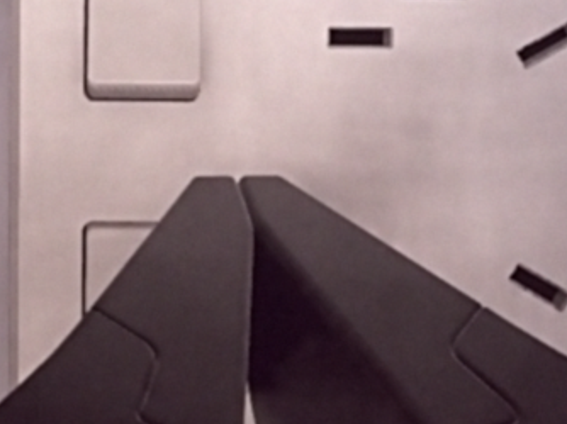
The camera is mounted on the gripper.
**Question:** Could you work out how far sideways the hand needs to shift to line up with pixel column 301, row 43?
**Answer:** Right 12 millimetres.

**Question:** Could you estimate how far pixel column 301, row 43 is from the camera?
**Answer:** 137 millimetres.

**Question:** How far do you have to raise or lower the gripper, in its own frame, to point straight at pixel column 301, row 43?
**Answer:** Up 8 millimetres.

